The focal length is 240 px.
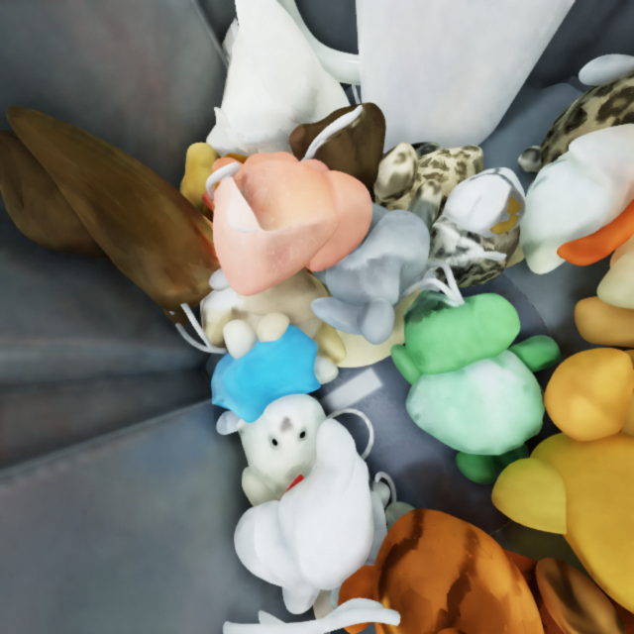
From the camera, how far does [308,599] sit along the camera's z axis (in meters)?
0.072

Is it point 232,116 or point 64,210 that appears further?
point 232,116

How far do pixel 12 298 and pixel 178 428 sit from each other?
0.060m

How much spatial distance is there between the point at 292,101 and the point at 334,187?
0.066 m

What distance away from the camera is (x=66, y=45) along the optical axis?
79 millimetres

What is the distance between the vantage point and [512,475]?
0.070 meters

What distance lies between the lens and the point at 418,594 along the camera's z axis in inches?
2.23

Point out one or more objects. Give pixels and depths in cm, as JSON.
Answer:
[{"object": "green plush turtle", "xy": [485, 397], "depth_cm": 7.8}, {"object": "coral plush toy", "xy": [273, 199], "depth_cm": 6.7}, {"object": "plush bear", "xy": [254, 388], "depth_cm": 8.6}, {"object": "grey plush elephant", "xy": [369, 272], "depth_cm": 8.0}]

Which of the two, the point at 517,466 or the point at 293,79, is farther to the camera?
the point at 293,79

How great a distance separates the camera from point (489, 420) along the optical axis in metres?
0.079

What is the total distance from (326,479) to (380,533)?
31 mm

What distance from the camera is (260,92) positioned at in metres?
0.093

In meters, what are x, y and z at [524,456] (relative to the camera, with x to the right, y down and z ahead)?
(0.077, 0.052, 0.090)

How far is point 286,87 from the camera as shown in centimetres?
9.4

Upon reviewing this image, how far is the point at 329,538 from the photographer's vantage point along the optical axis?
0.064m

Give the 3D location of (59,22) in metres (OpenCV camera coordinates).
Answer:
(-0.080, -0.091, 0.075)

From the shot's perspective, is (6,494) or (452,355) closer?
(6,494)

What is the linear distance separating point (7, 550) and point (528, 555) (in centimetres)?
15.4
